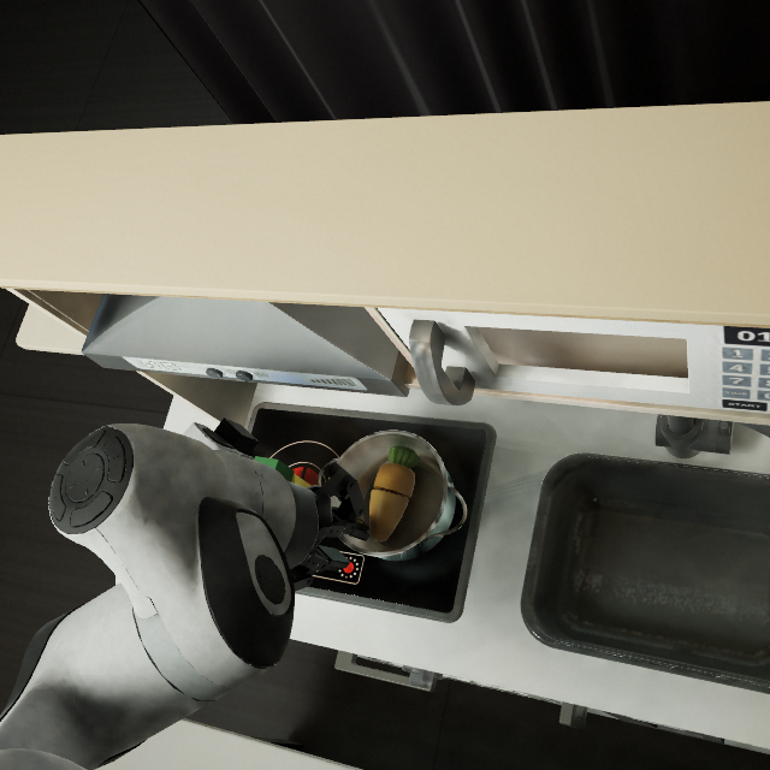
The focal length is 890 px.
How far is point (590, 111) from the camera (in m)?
0.489
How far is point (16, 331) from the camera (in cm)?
197.0
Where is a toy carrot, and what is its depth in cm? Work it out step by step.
Location: (391, 509)
Opposite edges: (384, 541), (390, 492)
Span in pixels = √((390 - 384)² + (541 - 492)²) = 49 px
Real span ≈ 4.7 cm
Distance from the camera = focal length · real span / span in pixels = 890 · 4.7 / 49 = 85.4 cm
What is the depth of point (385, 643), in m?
0.829
